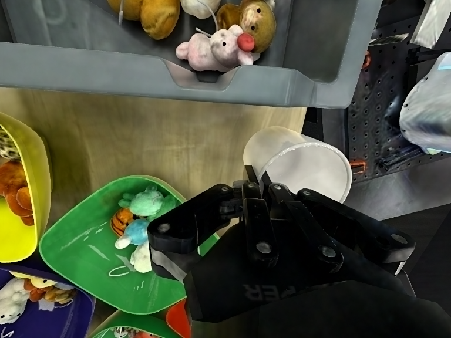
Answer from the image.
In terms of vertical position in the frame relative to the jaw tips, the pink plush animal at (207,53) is further up.
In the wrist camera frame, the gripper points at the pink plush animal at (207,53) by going up.
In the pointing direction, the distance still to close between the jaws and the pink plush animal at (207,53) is 7 cm.
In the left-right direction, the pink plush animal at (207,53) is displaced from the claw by 4 cm left.
